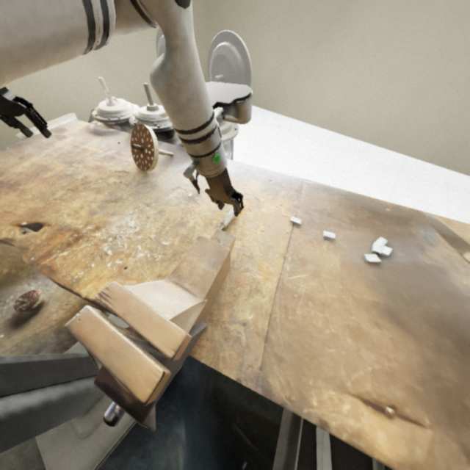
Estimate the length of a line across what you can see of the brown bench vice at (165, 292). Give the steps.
Real size: about 16.6 cm
Opposite edges: (134, 330), (209, 239)
Apparent size = sqrt((209 - 134)^2 + (330 - 239)^2) = 118 px
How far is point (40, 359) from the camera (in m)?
0.528
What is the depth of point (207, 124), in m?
0.202
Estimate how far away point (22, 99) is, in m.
0.361
